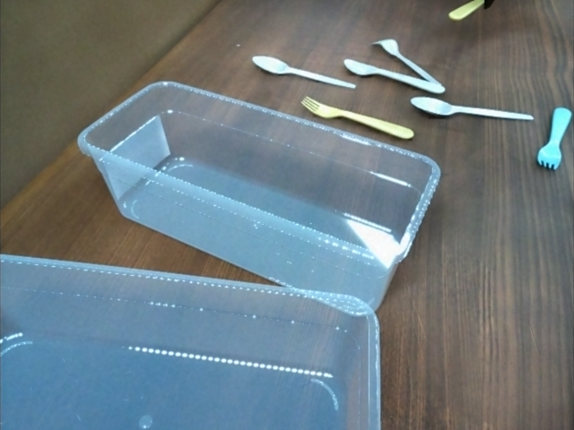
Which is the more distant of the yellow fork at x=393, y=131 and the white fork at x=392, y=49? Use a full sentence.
From the camera's viewpoint, the farther of the yellow fork at x=393, y=131 and the white fork at x=392, y=49 is the white fork.

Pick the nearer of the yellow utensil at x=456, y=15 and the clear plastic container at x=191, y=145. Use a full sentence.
The nearer to the camera, of the yellow utensil at x=456, y=15 and the clear plastic container at x=191, y=145, is the clear plastic container.

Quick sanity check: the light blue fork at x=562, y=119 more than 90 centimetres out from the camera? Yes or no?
no

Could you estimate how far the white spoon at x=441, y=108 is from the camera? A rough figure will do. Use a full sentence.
The white spoon at x=441, y=108 is at a depth of 62 centimetres.

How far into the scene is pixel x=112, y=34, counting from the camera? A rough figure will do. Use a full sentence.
The camera is separated from pixel x=112, y=34 by 60 centimetres.

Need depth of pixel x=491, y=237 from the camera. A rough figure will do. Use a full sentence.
From the viewpoint of this photo, pixel x=491, y=237 is 46 centimetres away.

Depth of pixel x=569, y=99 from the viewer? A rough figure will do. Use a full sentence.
The estimated depth of pixel x=569, y=99 from the camera is 64 centimetres.

